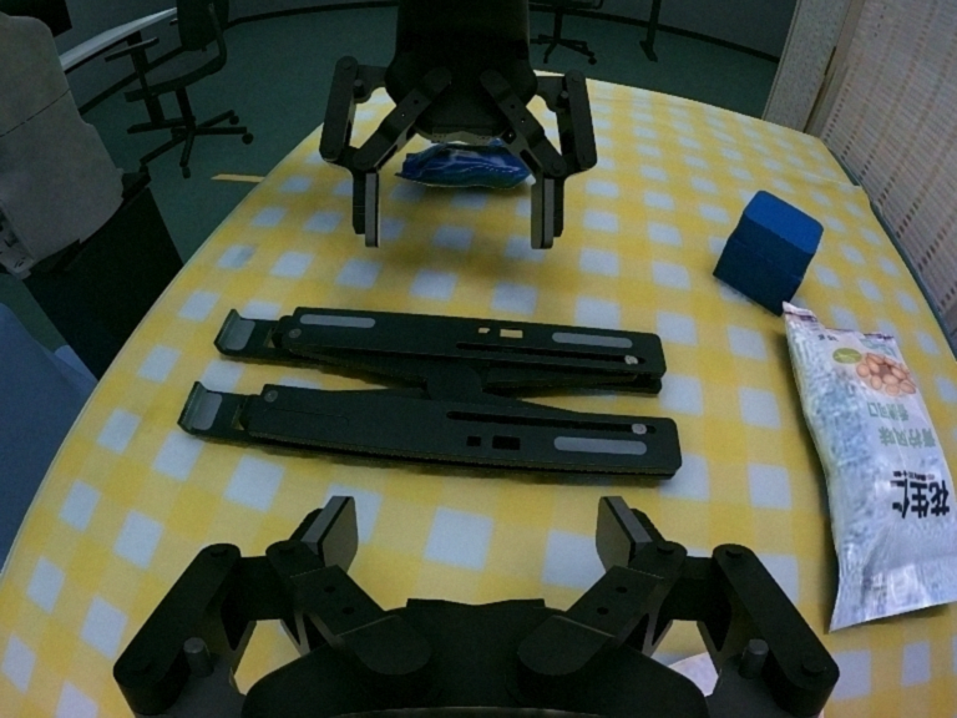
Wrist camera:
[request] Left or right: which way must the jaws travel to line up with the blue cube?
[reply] right
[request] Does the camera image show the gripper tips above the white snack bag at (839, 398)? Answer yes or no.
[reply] no
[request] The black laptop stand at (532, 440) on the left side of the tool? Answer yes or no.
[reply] no
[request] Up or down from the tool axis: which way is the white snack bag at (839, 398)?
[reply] up
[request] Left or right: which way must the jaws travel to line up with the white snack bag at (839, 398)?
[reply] right
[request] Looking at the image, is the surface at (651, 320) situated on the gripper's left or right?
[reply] right
